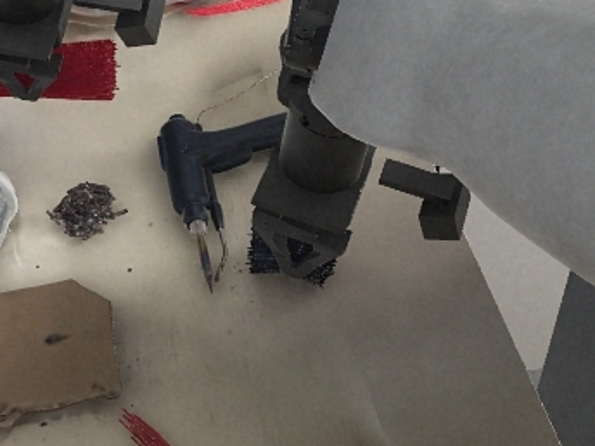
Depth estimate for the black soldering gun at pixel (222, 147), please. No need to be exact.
It's about 84 centimetres away.

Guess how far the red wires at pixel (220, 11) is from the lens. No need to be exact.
100 centimetres, roughly.

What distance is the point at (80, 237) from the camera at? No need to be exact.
Roughly 80 centimetres.

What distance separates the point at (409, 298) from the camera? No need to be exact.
Looks like 76 centimetres.

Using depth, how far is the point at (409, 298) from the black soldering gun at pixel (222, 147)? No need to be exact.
Best guess: 20 centimetres.

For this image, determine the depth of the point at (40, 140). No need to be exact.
The point at (40, 140) sits about 88 centimetres away.

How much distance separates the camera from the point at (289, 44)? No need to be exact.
The point at (289, 44) sits about 60 centimetres away.

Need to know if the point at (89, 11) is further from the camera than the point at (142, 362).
yes

